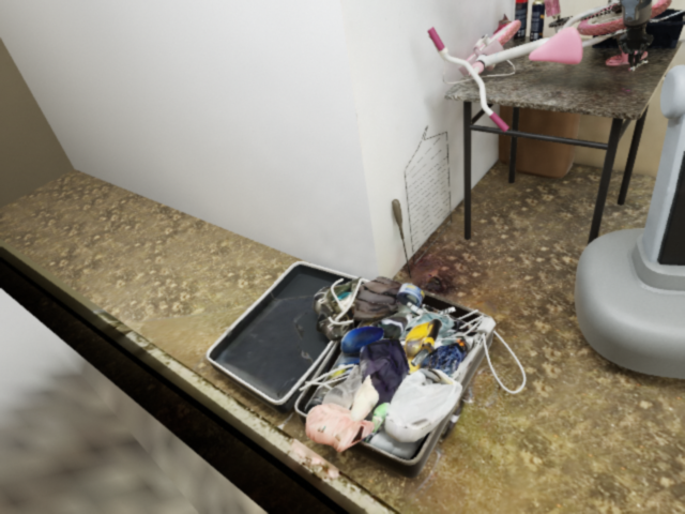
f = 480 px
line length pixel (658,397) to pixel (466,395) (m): 0.61
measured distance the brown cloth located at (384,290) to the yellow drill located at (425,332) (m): 0.32
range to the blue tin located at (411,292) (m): 1.86
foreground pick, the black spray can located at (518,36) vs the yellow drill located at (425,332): yellow drill
